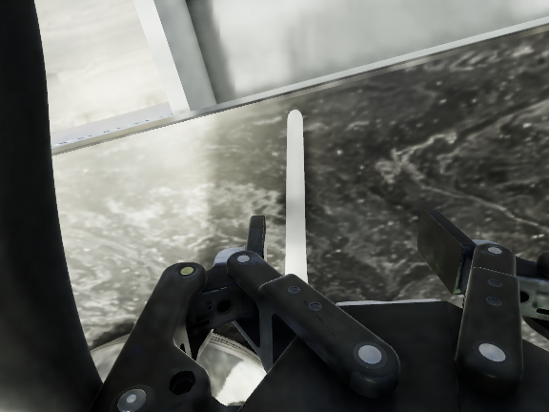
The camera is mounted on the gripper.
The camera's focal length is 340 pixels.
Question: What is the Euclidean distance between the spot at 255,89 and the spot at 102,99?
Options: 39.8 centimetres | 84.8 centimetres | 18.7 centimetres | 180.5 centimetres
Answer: 84.8 centimetres

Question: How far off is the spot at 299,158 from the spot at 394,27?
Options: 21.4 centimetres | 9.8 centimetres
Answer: 21.4 centimetres

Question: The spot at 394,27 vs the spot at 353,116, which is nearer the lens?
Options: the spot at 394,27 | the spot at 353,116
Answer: the spot at 353,116

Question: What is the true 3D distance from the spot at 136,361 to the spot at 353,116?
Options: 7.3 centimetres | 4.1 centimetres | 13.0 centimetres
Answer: 13.0 centimetres

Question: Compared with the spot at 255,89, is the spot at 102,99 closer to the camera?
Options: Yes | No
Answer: No

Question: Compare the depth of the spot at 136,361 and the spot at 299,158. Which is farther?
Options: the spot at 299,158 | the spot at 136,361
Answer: the spot at 299,158

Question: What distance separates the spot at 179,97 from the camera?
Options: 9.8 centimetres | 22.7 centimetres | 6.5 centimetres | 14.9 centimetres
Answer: 22.7 centimetres

